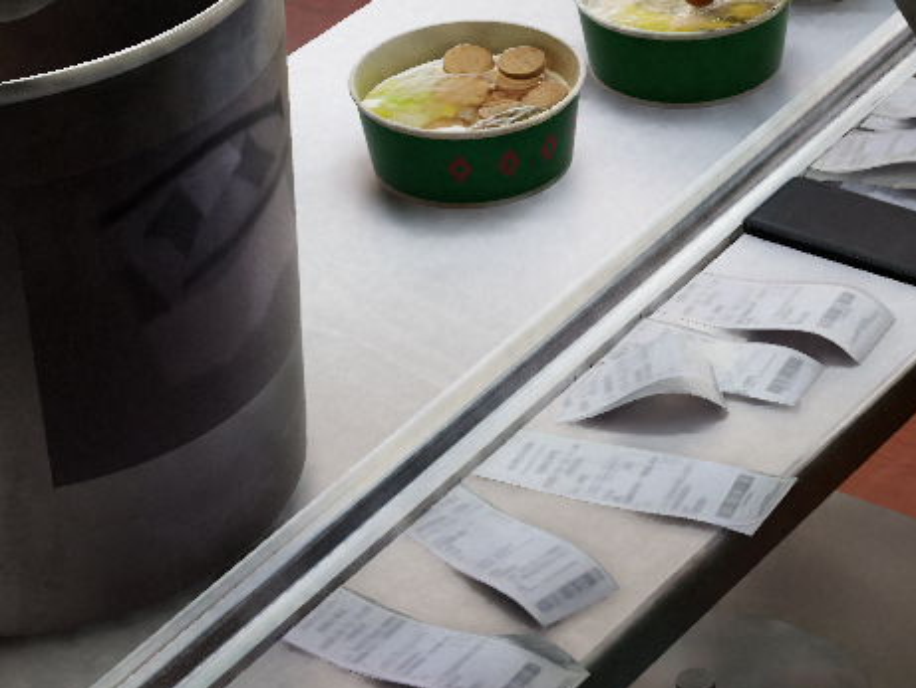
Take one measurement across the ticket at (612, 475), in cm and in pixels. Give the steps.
Real span ≈ 18.0 cm
Edges: (494, 453), (774, 507)
Span in the image = √((774 − 494)² + (507 − 453)²) = 285 px
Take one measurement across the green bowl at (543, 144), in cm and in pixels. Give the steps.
Real span ≈ 14.9 cm
Edges: (360, 114), (578, 114)
Span in the image = 578 − 360 = 218 px
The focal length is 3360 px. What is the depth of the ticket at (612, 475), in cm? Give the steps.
Depth = focal length × real span ÷ span in the image = 3360 × 18.0 ÷ 285 = 212.2 cm
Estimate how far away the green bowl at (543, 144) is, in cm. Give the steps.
Depth = focal length × real span ÷ span in the image = 3360 × 14.9 ÷ 218 = 229.7 cm
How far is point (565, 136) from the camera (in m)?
2.301
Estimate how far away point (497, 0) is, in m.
2.543
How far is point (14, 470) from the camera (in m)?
1.846
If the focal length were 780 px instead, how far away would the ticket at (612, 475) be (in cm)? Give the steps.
Depth = focal length × real span ÷ span in the image = 780 × 18.0 ÷ 285 = 49.3 cm
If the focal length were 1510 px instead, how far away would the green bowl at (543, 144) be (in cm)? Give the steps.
Depth = focal length × real span ÷ span in the image = 1510 × 14.9 ÷ 218 = 103.2 cm
